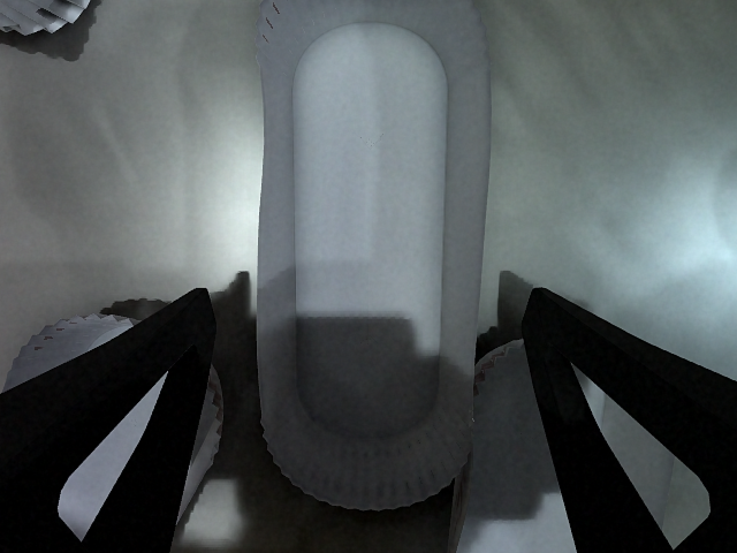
Q: What's the range from the camera to the spot at pixel x=306, y=517? Report lengths in m. Return JSON.
A: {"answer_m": 0.160}
Q: Let me check the distance from the spot at pixel x=122, y=218 to the spot at pixel x=143, y=544. Report lengths in m. Return JSON.
A: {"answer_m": 0.098}
Q: How far does the spot at pixel x=143, y=544 lie from the point of view of this shot? Report lengths in m. Return JSON.
A: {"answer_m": 0.085}
Q: Let me know the depth of the spot at pixel x=122, y=218. Report lengths in m. Return JSON.
A: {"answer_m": 0.143}
Q: Straight-line distance, the spot at pixel x=299, y=364 to the spot at pixel x=36, y=353? Report lengths in m. Return JSON.
A: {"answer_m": 0.077}
Q: Looking at this photo, what's the depth of the spot at pixel x=36, y=353? Report lengths in m. Return JSON.
A: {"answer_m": 0.125}
Q: Judging from the image, how far is the spot at pixel x=306, y=517 from the spot at pixel x=282, y=545? Report lengths in m. Return JSON.
A: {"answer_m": 0.014}
Q: Determine whether the spot at pixel x=562, y=205 is located at a distance greater than 0.09m from the camera. Return JSON.
A: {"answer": true}
